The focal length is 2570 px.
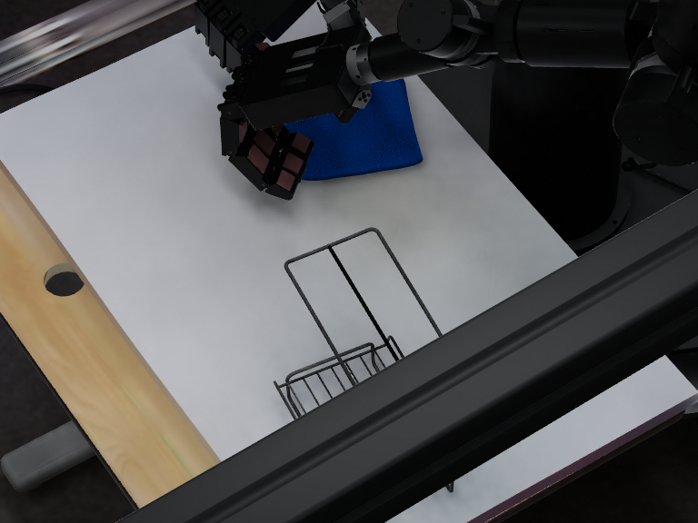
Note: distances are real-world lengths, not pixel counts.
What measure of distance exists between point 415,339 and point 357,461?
1.800 m

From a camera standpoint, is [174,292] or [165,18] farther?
[165,18]

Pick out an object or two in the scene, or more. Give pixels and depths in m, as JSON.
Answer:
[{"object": "wire rack", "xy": [333, 244], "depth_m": 2.678}]

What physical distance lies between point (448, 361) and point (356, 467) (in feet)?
0.230

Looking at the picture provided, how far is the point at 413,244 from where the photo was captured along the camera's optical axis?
3.013 meters

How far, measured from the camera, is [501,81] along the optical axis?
3098 millimetres

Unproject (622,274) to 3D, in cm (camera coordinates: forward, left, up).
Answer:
(119.4, -12.7, -0.6)

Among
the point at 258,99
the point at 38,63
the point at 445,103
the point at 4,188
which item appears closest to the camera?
the point at 258,99

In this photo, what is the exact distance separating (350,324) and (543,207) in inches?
15.49

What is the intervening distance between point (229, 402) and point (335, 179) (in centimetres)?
34.5

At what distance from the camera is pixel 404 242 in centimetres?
301.4

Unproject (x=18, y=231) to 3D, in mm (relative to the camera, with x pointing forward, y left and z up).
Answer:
(3059, 394, 36)

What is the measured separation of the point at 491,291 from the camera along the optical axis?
2.968 meters

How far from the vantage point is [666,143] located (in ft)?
8.306

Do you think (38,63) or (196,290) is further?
(38,63)

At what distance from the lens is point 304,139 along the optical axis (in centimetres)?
303.4

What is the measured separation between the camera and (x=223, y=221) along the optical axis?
3.038m

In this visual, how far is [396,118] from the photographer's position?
310.5cm
